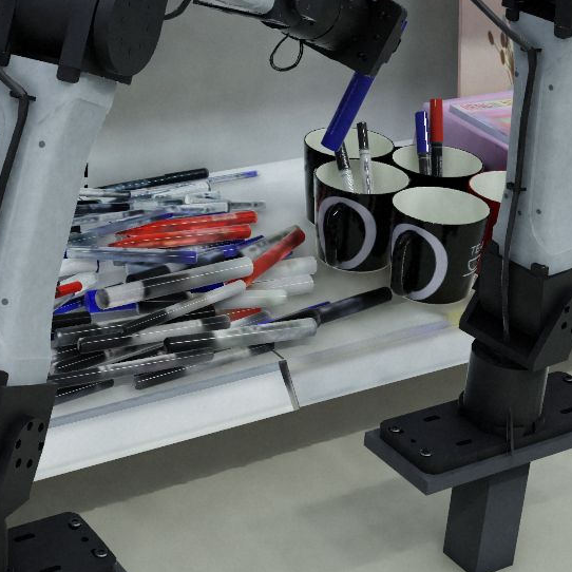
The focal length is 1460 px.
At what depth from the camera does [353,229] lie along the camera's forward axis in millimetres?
1399

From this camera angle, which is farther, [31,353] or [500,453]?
[500,453]

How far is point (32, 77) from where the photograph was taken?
0.87 m

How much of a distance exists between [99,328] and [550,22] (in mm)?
456

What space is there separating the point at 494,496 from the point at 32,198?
0.50m

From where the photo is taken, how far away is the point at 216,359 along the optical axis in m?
1.23

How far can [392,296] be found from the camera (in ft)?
4.48

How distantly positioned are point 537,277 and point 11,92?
0.43 m

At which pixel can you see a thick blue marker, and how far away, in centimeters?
(335, 131), 135.1 centimeters

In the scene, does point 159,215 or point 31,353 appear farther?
point 159,215

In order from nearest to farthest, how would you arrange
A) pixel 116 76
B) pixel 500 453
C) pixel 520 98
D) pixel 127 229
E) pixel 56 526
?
pixel 116 76, pixel 56 526, pixel 520 98, pixel 500 453, pixel 127 229

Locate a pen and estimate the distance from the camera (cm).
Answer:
(224, 233), 144.3 cm

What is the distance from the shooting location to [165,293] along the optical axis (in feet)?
4.18

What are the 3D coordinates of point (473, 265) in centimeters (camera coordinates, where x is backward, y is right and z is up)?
(-136.7, 17.5, 1.9)

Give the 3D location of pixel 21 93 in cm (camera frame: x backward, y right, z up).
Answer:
(-86.1, -15.6, 11.4)

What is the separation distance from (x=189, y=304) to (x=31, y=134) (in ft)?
1.34

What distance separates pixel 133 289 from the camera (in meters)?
1.25

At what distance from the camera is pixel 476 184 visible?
144.8 centimetres

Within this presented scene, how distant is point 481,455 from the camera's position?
113.1cm
